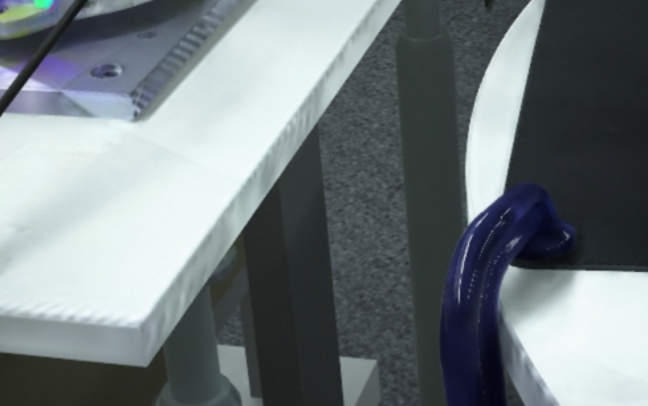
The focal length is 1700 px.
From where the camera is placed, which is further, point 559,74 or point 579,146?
point 559,74

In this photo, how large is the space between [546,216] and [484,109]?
0.14m

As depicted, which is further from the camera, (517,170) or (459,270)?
(517,170)

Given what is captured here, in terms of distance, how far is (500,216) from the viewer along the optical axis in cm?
69.7

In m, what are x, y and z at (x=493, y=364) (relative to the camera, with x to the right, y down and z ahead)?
(0.071, 0.067, 0.706)

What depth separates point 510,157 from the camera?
2.692ft

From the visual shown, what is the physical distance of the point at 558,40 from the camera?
938 mm

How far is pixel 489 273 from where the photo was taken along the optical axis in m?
0.70

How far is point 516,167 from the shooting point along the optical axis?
2.658 ft

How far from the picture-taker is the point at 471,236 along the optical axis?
0.69 m

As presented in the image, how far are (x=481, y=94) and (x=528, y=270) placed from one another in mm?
180

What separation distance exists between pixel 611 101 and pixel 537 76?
0.05 m

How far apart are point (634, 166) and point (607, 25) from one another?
0.17 meters

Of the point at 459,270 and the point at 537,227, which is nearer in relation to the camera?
the point at 459,270

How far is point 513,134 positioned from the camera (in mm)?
846

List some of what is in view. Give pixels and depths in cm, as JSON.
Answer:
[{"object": "blue curved tube", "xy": [475, 370], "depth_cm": 69.1}]

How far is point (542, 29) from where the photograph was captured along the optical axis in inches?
37.50

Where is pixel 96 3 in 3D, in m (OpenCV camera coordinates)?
(-0.119, -0.104, 0.891)
